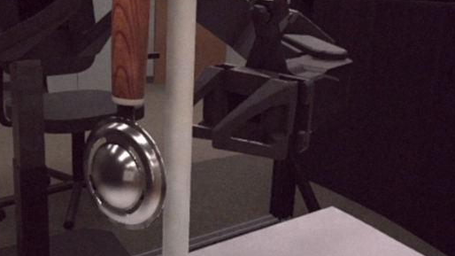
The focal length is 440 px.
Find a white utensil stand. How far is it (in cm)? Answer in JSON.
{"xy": [184, 56], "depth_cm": 29.1}
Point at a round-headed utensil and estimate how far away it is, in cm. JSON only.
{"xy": [119, 174], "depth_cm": 26.2}
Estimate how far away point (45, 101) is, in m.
1.844
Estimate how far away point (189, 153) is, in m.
0.311
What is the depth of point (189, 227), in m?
1.873
